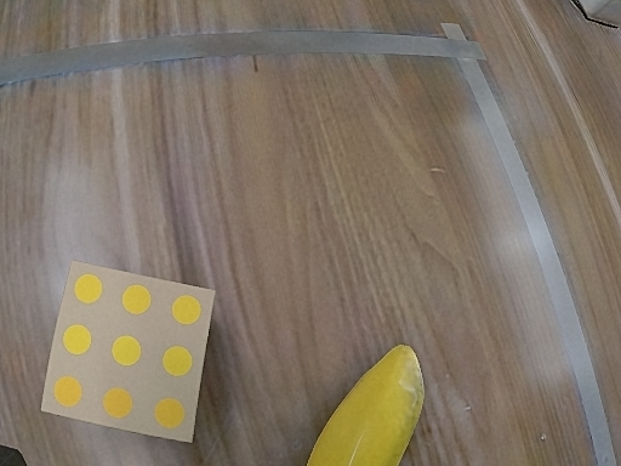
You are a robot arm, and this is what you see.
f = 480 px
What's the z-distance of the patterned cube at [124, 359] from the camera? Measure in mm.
155

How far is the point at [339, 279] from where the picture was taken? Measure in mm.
246

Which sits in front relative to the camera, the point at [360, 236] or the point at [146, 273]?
point at [146, 273]

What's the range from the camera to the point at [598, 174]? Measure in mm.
331

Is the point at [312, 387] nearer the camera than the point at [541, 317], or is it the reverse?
point at [312, 387]

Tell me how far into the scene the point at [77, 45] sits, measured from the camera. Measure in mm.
251

